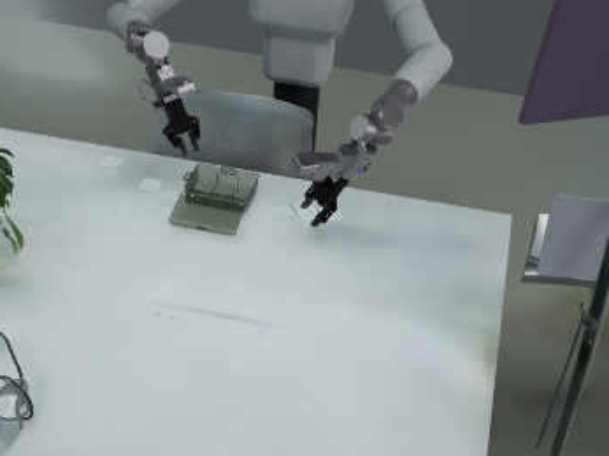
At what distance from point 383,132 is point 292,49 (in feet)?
1.970

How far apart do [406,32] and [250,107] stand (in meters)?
0.453

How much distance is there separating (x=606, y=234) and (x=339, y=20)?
37.35 inches

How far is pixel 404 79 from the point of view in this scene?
99.60 inches

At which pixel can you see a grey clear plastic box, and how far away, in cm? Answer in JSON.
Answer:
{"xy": [222, 199], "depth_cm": 265.1}

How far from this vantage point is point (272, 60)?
2.941 metres

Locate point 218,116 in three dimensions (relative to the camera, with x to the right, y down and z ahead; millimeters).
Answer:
(-224, -291, 2862)

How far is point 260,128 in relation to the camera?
2848 millimetres

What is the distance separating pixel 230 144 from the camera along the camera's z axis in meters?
2.875

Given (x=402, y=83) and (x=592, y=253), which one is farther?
(x=402, y=83)

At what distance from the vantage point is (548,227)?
2.262m

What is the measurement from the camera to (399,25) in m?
2.707

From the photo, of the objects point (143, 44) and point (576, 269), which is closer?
point (576, 269)

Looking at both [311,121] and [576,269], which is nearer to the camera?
[576,269]

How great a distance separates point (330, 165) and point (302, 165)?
0.246ft

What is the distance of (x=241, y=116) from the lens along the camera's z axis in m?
2.855

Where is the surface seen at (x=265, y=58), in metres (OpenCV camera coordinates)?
(-0.104, -0.455, 2.953)

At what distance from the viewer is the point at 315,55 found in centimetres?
290.6
